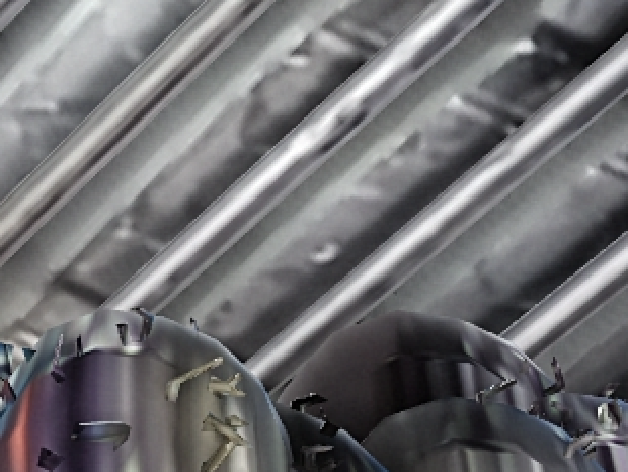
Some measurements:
If I'm looking through this camera, how far away is the spot at pixel x=59, y=55? Answer: Approximately 16.4 cm
Say the depth of the spot at pixel x=481, y=177. Answer: Approximately 16.0 cm
What is the distance between the camera and the spot at pixel x=203, y=17? Answer: Approximately 15.4 cm
distance from camera to the spot at pixel x=150, y=276? Answer: Approximately 16.4 cm
What's the distance to the spot at pixel x=351, y=108 from the camera position? Answer: Approximately 15.7 cm
30 cm — is the spot at pixel x=495, y=229 closer than that to the camera? Reply YES or NO. Answer: YES
Say the depth of the spot at pixel x=29, y=92. Answer: Approximately 16.6 cm
